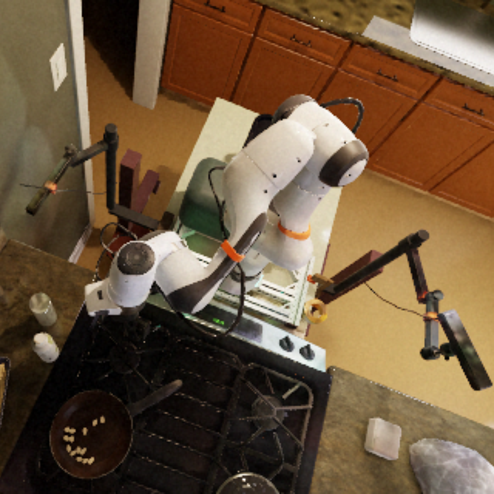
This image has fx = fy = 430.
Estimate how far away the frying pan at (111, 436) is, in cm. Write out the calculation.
Real size ≈ 16.8 cm
Opposite edges: (80, 393), (132, 433)
Apparent size = √((132 − 80)² + (433 − 393)²) = 66 px
Depth = focal length × real size / apparent size = 430 × 16.8 / 66 = 109.5 cm
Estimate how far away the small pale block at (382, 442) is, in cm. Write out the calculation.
Real size ≈ 9.6 cm
Opposite edges: (380, 456), (386, 421)
Apparent size = √((386 − 380)² + (456 − 421)²) = 36 px
Depth = focal length × real size / apparent size = 430 × 9.6 / 36 = 114.7 cm
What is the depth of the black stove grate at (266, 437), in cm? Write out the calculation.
Real size ≈ 22.0 cm
Opposite edges: (225, 426), (302, 447)
Apparent size = √((302 − 225)² + (447 − 426)²) = 80 px
Depth = focal length × real size / apparent size = 430 × 22.0 / 80 = 118.2 cm
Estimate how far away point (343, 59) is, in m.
2.151
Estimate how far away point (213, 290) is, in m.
0.854
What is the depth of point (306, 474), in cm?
120.4
